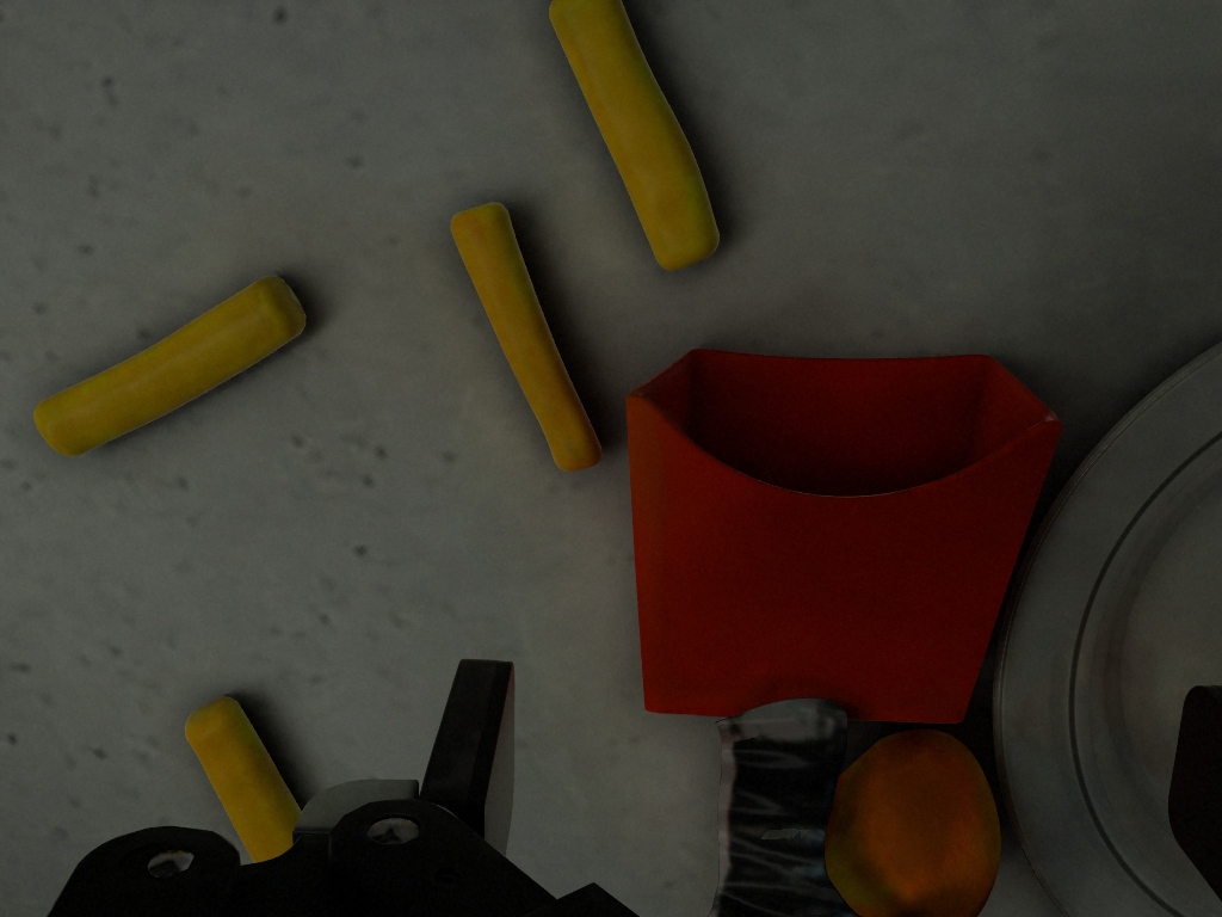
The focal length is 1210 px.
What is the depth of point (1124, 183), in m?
0.227
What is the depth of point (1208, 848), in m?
0.146
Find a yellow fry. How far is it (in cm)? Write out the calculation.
Location: (98, 407)
Edge pixels: (45, 440), (298, 299)
Size in pixels = √((298 - 45)² + (440 - 299)²) = 290 px
True size ≈ 5.5 cm
Depth = focal length · true size / size in pixels = 1210 · 5.5 / 290 = 22.9 cm
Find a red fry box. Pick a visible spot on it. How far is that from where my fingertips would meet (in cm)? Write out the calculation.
Where the fingertips would meet: pixel (829, 687), depth ≈ 16.8 cm
Red fry box: pixel (899, 514), depth ≈ 20.6 cm
Ahead = object depth - fingertip depth = 20.6 - 16.8 = 3.8 cm
Right of the fingertips ≈ 1.9 cm
Down from the fingertips ≈ -2.2 cm
Distance = √(ahead² + right² + down²) = √(3.8² + 1.9² + (-2.2)²) = 4.8 cm
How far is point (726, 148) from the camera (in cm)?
22.6
